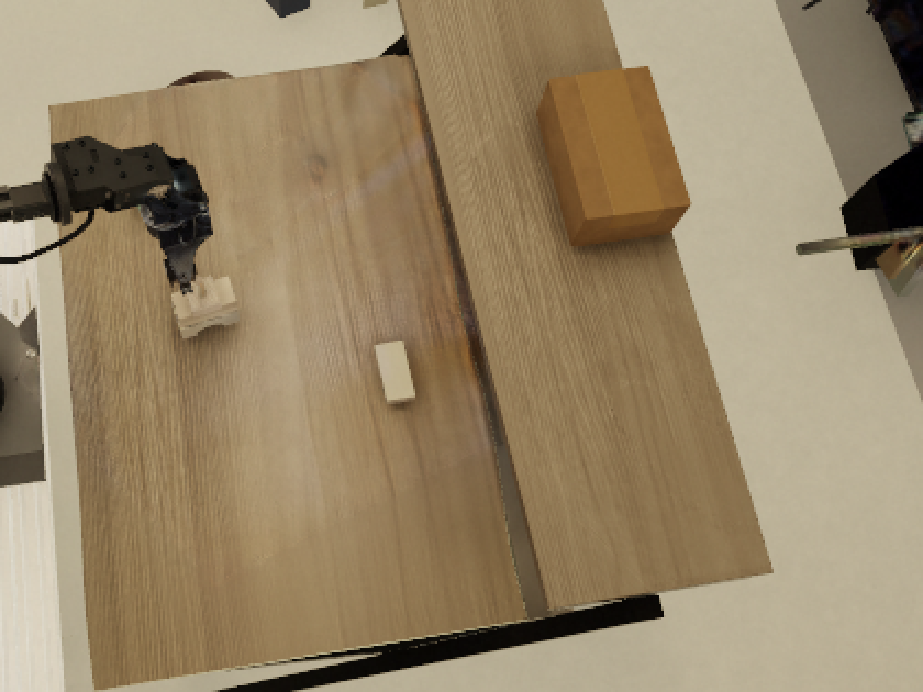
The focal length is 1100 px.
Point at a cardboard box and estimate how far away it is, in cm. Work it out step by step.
Pixel: (590, 148)
Edges: (591, 72), (634, 239)
Size in pixels = √((634 - 591)² + (239 - 72)²) = 172 px
Physical size ≈ 16.1 cm
Distance from the camera = focal length · physical size / size in pixels = 1100 · 16.1 / 172 = 103.0 cm
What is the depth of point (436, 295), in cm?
115.9
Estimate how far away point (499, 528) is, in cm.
107.0
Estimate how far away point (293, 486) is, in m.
1.08
